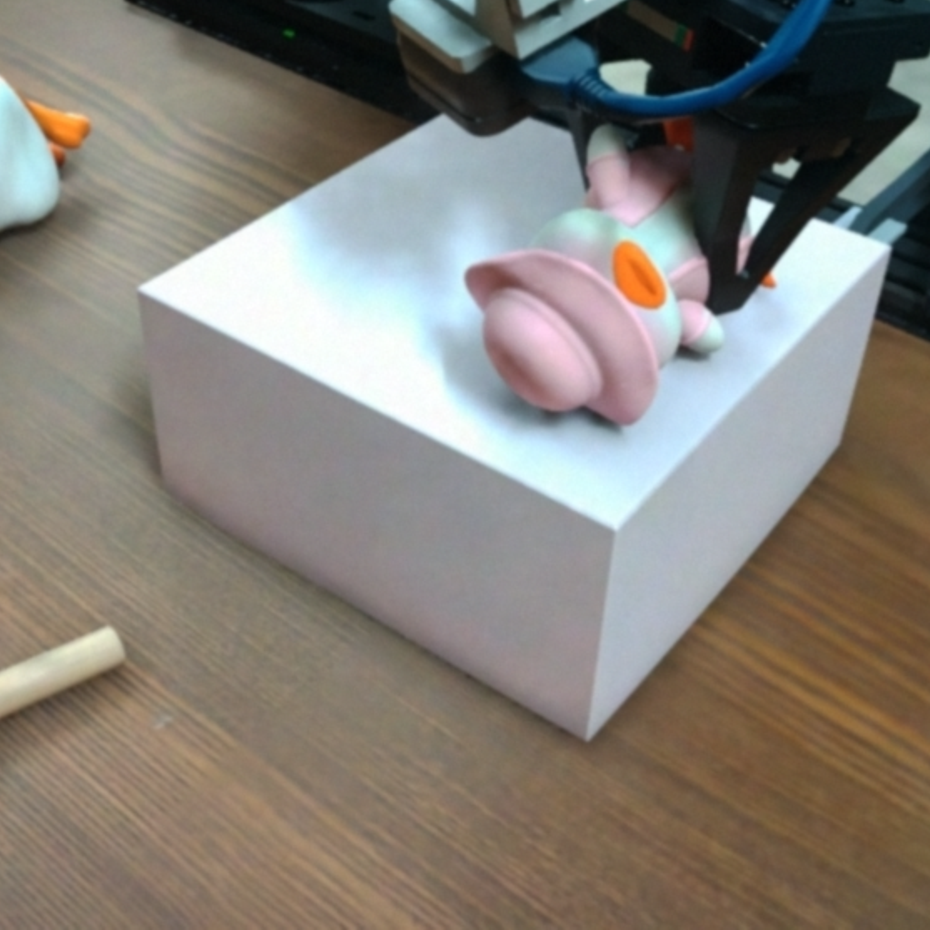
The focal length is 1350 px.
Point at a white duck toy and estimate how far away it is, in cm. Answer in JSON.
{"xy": [576, 339], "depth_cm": 36.8}
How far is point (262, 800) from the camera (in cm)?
40.6
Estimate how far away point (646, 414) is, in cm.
40.5
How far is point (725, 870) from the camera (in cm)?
39.3
